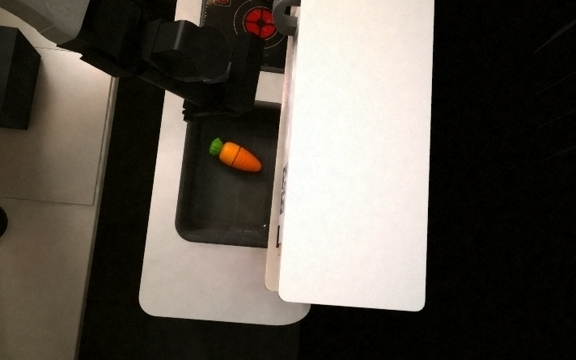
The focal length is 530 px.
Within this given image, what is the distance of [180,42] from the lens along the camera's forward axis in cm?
55.7

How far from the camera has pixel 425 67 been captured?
49.4 cm

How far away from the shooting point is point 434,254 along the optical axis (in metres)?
1.446

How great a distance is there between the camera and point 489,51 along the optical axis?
1.575 meters

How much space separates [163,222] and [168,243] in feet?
0.115

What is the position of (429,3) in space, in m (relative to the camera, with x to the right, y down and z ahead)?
(0.135, -0.168, 0.507)

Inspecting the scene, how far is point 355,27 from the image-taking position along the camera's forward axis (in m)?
0.493

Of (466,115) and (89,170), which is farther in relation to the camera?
(466,115)

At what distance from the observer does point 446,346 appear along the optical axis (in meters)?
1.406

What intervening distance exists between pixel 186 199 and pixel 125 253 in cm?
56.4

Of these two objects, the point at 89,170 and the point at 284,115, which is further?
the point at 89,170

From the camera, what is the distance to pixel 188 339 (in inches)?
52.59

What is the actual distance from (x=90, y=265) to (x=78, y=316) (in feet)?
0.286

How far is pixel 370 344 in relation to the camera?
138.3 cm

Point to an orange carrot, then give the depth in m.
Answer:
(252,163), 0.898 m

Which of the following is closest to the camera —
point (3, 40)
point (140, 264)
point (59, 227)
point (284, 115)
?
point (284, 115)

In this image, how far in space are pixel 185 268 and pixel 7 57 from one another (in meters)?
0.438

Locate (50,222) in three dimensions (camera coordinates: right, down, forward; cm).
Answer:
(-41.3, 7.3, 93.2)
